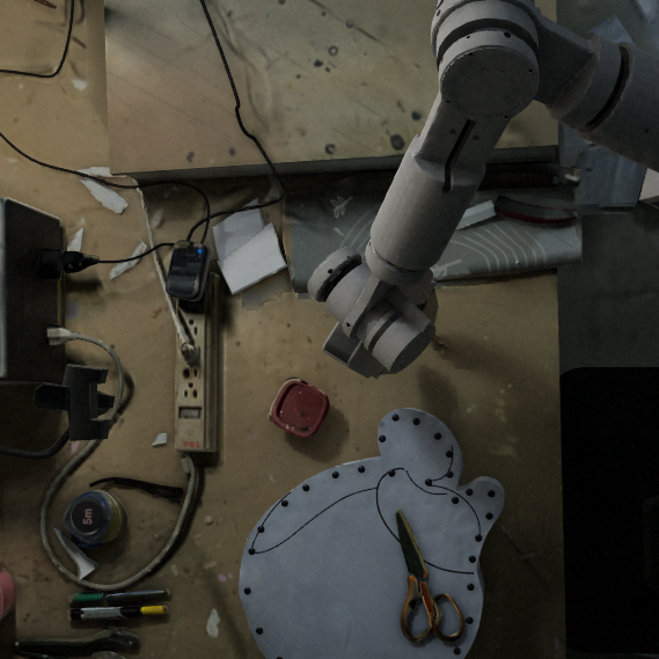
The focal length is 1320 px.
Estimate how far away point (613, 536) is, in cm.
236.6
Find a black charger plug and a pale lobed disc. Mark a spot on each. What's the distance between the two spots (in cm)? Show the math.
Black charger plug: pixel (183, 272), depth ~ 182.9 cm
Pale lobed disc: pixel (338, 634), depth ~ 174.8 cm
Gap in the image plane ~ 52.8 cm
Depth gap = 182.9 - 174.8 = 8.1 cm
Distance = sqrt(gap in the image plane**2 + depth gap**2) = sqrt(52.8**2 + 8.1**2) = 53.4 cm
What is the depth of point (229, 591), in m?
1.868
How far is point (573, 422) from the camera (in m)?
2.428
